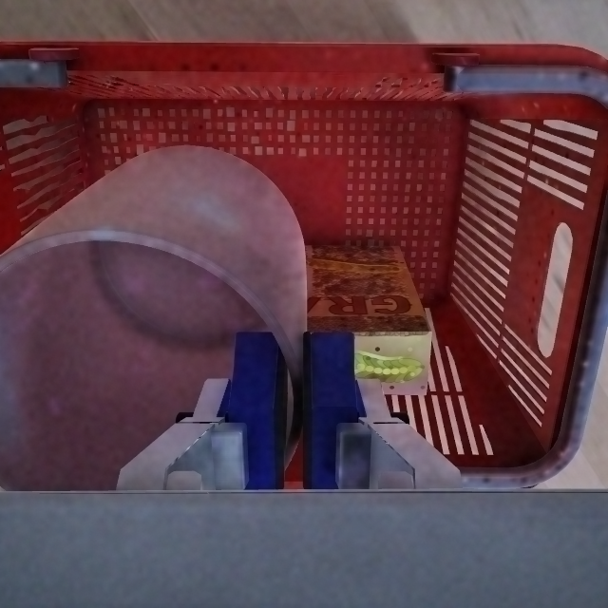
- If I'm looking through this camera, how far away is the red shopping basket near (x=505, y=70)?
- about 229 millimetres
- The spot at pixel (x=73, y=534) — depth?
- about 88 millimetres
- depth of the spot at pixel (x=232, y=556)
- about 84 millimetres
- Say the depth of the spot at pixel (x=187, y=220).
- about 144 millimetres
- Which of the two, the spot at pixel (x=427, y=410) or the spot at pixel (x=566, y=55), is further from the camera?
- the spot at pixel (x=427, y=410)
